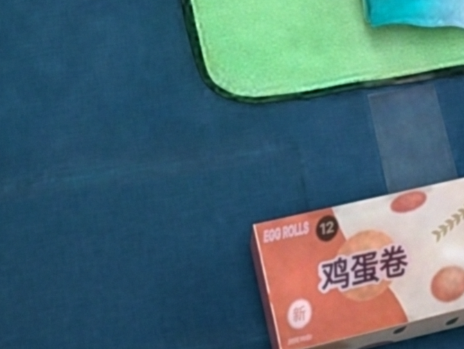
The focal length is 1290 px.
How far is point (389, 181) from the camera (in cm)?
93.2
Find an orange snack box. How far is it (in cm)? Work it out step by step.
Pixel: (385, 266)
Edge pixels: (413, 189), (444, 329)
Size in pixels = sqrt((444 - 413)^2 + (329 - 189)^2) = 143 px
Actual size ≈ 9.6 cm
Depth = focal length * actual size / size in pixels = 1290 * 9.6 / 143 = 86.6 cm
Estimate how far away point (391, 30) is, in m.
0.983
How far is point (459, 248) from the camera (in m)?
0.860
